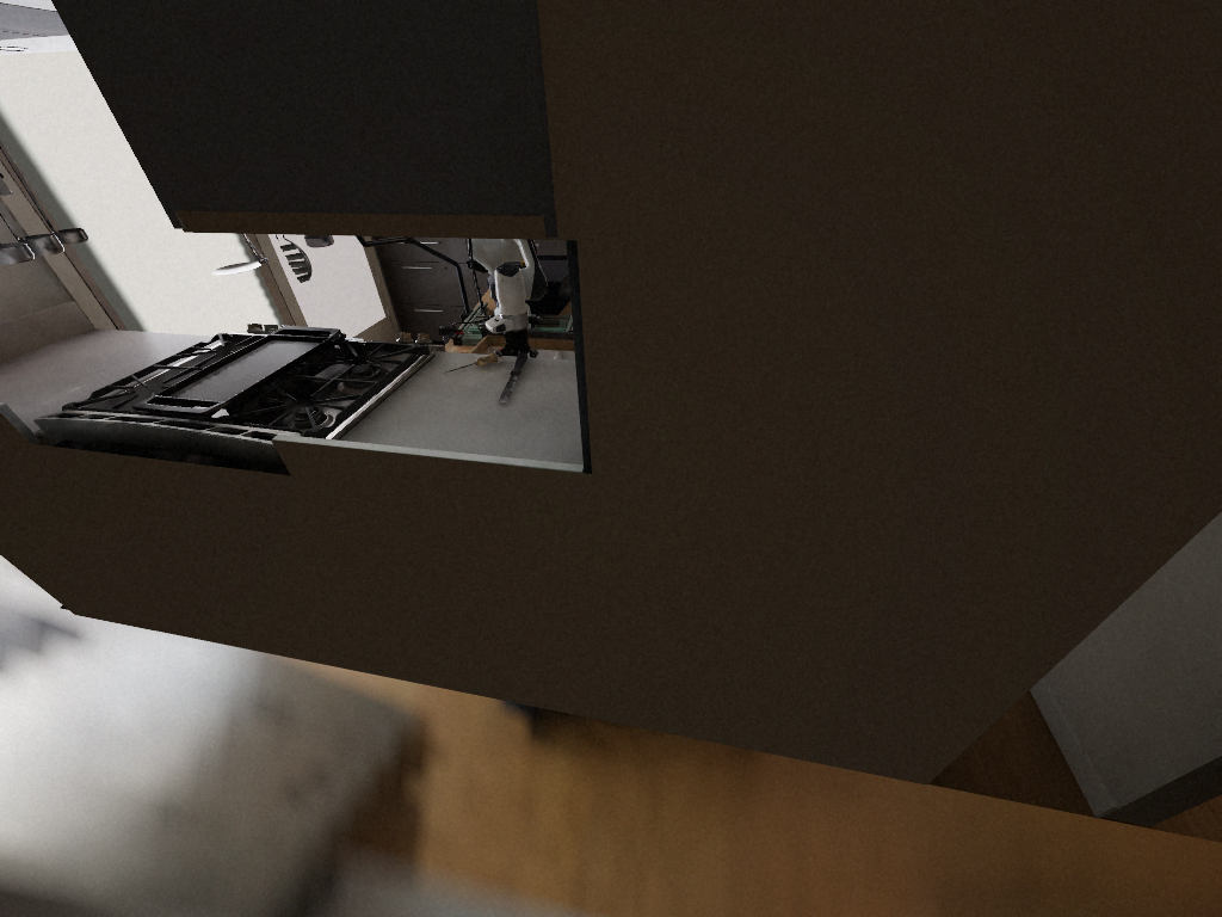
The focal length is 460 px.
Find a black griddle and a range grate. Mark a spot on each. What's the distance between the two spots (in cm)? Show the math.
Black griddle: pixel (217, 385), depth ≈ 124.6 cm
Range grate: pixel (397, 349), depth ≈ 148.7 cm
Difference across the image ≈ 40.5 cm
Depth difference = 148.7 - 124.6 = 24.1 cm
Straight-line distance = √(difference across the image² + depth difference²) = √(40.5² + 24.1²) = 47.1 cm
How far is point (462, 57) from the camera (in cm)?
51.1
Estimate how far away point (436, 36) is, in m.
0.50
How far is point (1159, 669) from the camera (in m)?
1.13
